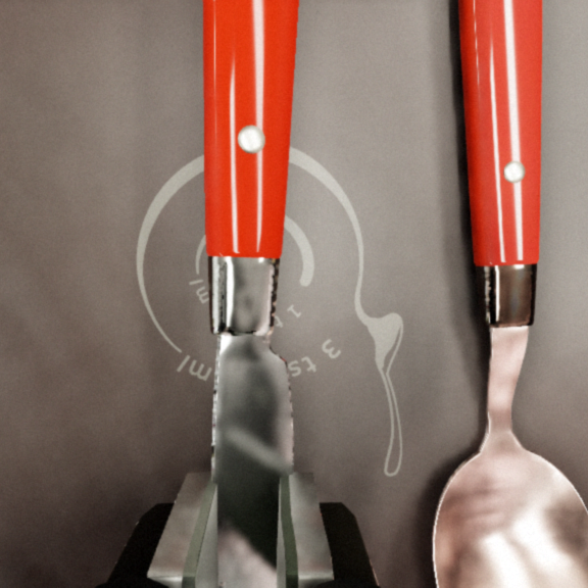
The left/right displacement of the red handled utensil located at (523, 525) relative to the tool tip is 0.067 meters to the right.
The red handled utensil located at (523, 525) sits 0.130 meters from the camera.
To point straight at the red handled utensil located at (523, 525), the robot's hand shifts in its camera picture down.
